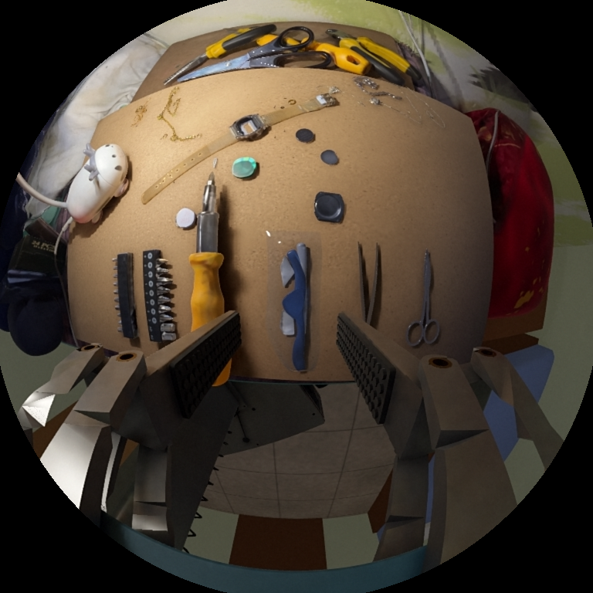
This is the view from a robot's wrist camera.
Question: depth of the clear sleeve at 301,262
(in centimetres) No need to be exact.
Answer: 16 centimeters

Question: is the camera less than 7 centimeters away from the plain black bit strip at 123,264
(yes/no)
Answer: No

Question: From the yellow screwdriver at 206,263, how far is the point at 369,393, in centimetres? No need to be exact.
Answer: 13 centimeters

Question: The yellow screwdriver at 206,263 is how far from the camera, in centimetres? No need to be exact.
Answer: 14 centimeters

Question: Q: distance between the clear sleeve at 301,262 and the plain black bit strip at 123,264, in centimetres? No need to be exact.
Answer: 17 centimeters

Question: From the camera's viewpoint, is the white animal shaped lamp at 101,177 closer in than the point at 477,196? (yes/no)
Answer: Yes

